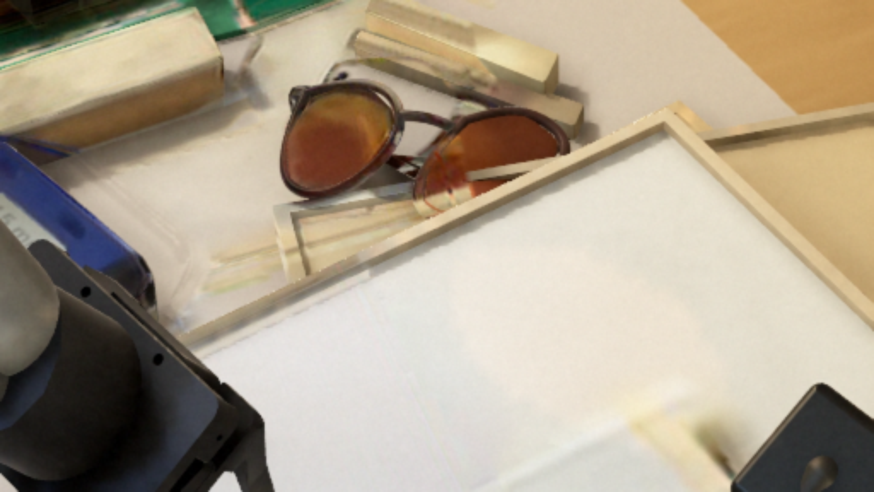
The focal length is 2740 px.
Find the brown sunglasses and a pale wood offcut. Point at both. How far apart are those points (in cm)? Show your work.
Brown sunglasses: pixel (320, 127), depth ~ 123.2 cm
Pale wood offcut: pixel (48, 120), depth ~ 125.4 cm
Gap in the image plane ~ 12.5 cm
Depth gap = 125.4 - 123.2 = 2.2 cm
Straight-line distance = sqrt(gap in the image plane**2 + depth gap**2) = sqrt(12.5**2 + 2.2**2) = 12.7 cm
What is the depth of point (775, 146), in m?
1.217
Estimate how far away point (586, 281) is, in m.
1.105
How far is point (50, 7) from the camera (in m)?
1.333
